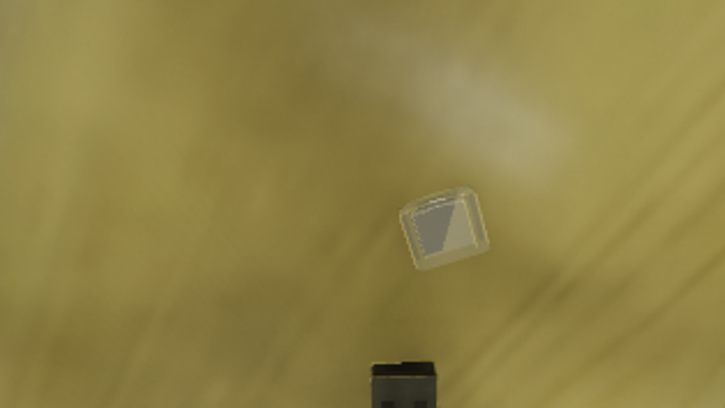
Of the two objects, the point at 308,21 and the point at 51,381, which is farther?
the point at 51,381

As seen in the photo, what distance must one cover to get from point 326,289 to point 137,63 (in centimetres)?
6.3

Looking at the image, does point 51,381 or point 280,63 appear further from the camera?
point 51,381

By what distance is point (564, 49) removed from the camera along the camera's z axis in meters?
0.095

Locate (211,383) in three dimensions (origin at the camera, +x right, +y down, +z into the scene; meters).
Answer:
(-0.041, 0.051, 0.122)

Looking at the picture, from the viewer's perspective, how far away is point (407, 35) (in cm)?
9.6

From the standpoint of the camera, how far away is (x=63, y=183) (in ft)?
0.355

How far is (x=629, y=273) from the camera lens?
0.355 ft

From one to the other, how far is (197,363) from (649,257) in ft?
0.403

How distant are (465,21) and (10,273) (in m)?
0.121

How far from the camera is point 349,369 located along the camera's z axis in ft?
0.392

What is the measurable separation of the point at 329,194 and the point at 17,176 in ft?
0.226

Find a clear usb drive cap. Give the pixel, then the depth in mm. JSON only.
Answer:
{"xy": [432, 222], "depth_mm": 98}

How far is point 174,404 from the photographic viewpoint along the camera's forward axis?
125 millimetres

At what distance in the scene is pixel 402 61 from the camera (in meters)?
0.098

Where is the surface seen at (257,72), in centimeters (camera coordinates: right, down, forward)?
(-2.1, -2.6, 10.0)

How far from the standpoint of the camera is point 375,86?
99 millimetres
